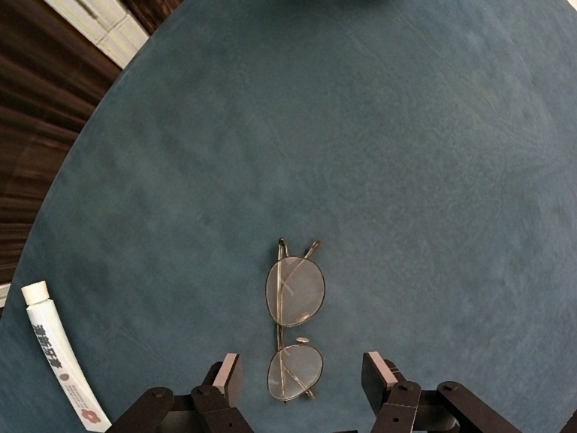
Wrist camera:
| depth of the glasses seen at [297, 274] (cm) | 22 |
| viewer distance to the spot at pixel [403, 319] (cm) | 23 |
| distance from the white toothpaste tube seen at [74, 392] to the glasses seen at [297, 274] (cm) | 27 |
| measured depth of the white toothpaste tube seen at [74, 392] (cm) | 22 |
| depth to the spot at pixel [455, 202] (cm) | 23 |
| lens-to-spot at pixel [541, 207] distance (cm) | 23 |
